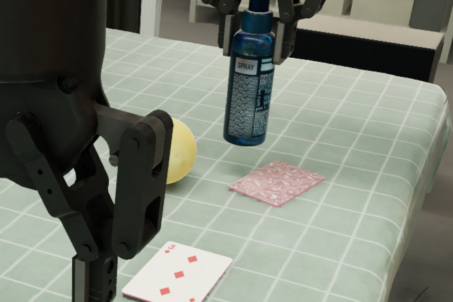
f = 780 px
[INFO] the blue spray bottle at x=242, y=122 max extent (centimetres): 12.1
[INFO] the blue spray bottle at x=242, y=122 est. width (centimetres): 4.0
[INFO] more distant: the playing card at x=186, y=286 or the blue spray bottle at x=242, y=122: blue spray bottle
